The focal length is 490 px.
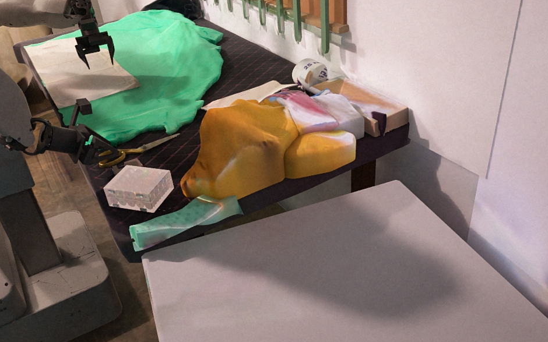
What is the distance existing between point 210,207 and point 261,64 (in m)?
0.865

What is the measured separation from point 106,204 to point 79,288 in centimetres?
66.9

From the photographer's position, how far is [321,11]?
1435 mm

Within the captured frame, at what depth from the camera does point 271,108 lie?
1256mm

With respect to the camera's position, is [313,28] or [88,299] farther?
[88,299]

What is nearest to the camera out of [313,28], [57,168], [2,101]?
[2,101]

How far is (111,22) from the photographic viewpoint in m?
2.414

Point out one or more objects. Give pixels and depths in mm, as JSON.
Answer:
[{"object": "mustard yellow fabric", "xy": [256, 155], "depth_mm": 1104}, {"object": "patterned cloth", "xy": [302, 111], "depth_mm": 1252}, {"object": "black cloth", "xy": [185, 7], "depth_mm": 2287}, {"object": "translucent plastic organizer box", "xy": [145, 190], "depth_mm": 1093}, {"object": "mint textured cloth", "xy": [155, 227], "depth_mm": 1021}, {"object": "white tub", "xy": [308, 76], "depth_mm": 1501}]

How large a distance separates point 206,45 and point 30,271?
1043 mm

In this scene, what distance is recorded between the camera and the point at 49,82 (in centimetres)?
180.1

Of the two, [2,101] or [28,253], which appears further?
[28,253]

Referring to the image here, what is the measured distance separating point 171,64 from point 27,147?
0.871 meters

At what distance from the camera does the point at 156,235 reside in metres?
1.040

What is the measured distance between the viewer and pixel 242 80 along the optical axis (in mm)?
1694

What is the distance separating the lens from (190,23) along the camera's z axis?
208.8 cm

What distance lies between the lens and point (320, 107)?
1.279 meters

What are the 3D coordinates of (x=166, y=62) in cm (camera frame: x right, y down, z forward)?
(-41.1, -41.4, 188.9)

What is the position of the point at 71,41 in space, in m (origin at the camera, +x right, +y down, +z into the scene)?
(-0.894, -0.571, 2.187)
